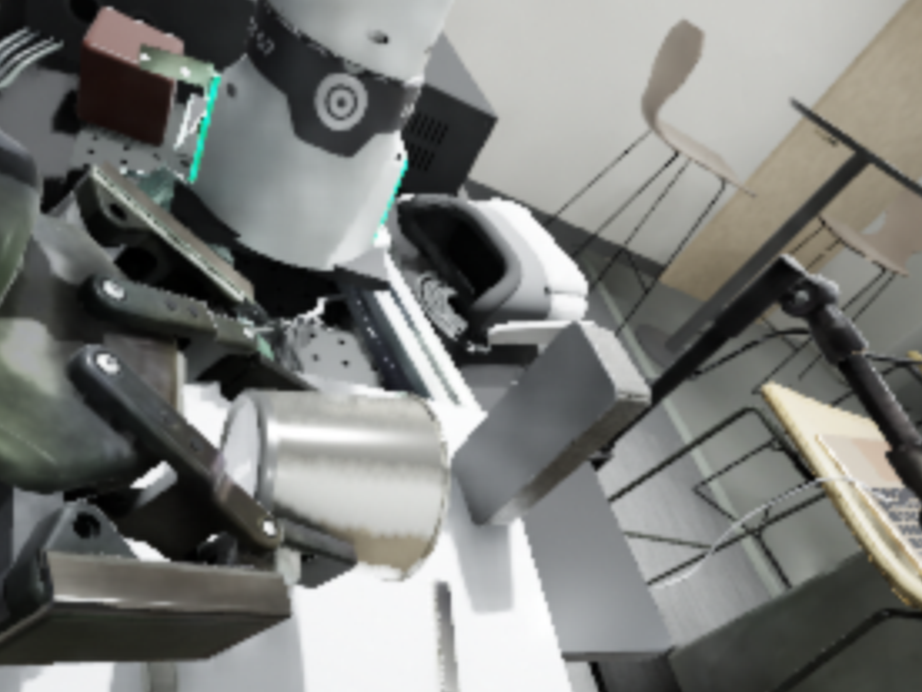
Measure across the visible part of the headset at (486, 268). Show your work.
Actual span: about 11.3 cm
Opposite edges: (454, 290), (544, 229)
Span in pixels = sqrt((544 - 454)^2 + (290 - 229)^2) = 109 px
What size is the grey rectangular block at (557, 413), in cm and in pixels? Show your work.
Actual span: about 12.8 cm
Opposite edges: (467, 504), (624, 347)
Span in pixels = sqrt((624 - 467)^2 + (504 - 347)^2) = 222 px
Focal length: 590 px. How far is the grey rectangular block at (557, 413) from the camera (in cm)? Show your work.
Depth = focal length * actual span / span in pixels = 590 * 12.8 / 222 = 34.0 cm
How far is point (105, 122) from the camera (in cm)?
52.6
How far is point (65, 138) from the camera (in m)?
0.515
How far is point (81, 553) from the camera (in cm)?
10.7
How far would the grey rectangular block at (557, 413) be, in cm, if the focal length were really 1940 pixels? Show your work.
Depth = focal length * actual span / span in pixels = 1940 * 12.8 / 222 = 111.9 cm
